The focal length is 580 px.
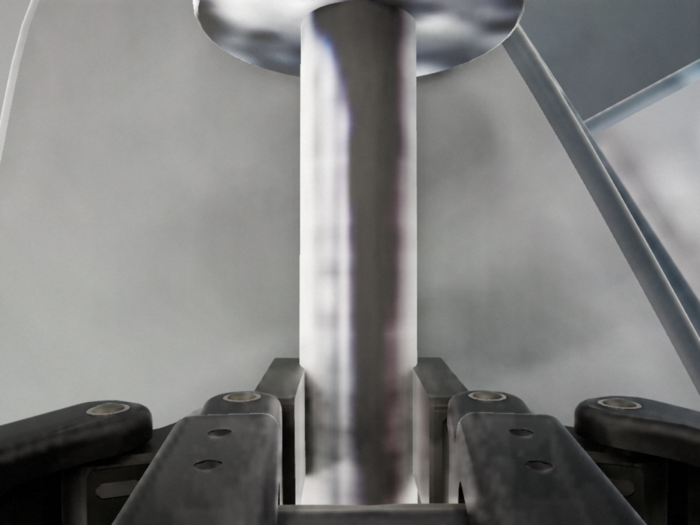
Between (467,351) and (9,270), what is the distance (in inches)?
6.19

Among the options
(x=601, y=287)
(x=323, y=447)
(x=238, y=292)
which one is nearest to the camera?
(x=323, y=447)

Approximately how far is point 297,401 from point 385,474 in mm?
26

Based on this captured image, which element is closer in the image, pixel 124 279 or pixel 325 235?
pixel 325 235

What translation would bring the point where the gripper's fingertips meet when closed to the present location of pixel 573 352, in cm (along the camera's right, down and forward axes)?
(5.9, -0.9, 2.5)

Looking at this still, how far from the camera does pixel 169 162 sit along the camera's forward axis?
0.619 ft

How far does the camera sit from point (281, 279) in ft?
0.586

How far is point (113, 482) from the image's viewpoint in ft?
0.256

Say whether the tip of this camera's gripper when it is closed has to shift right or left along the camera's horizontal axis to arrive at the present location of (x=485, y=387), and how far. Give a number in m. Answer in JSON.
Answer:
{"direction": "right", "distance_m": 0.037}

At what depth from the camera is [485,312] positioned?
0.541 ft

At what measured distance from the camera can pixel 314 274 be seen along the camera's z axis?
0.119 meters

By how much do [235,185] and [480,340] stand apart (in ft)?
0.291

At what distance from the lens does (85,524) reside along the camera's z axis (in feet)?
0.256

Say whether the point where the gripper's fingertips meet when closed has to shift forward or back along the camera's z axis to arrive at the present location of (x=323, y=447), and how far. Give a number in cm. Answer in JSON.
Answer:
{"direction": "back", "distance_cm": 1.8}

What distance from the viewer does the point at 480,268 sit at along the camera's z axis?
6.52 inches

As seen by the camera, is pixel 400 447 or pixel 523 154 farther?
pixel 523 154

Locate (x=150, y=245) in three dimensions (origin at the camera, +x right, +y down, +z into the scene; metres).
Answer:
(-0.065, -0.006, 0.189)

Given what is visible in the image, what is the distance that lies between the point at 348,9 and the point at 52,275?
140 mm

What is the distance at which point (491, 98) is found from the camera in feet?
0.546

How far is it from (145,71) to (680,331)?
0.180m

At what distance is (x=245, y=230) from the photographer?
18.2 cm

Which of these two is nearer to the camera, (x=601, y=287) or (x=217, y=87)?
(x=601, y=287)

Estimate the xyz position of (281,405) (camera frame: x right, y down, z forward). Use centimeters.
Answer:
(-1.1, 2.4, 9.7)

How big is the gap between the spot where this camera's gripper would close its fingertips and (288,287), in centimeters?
5.5

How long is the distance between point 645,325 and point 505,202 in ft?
0.164

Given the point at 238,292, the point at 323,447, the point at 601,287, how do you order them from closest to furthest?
the point at 323,447, the point at 601,287, the point at 238,292

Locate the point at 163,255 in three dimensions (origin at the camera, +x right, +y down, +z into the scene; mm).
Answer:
(-60, -2, 188)
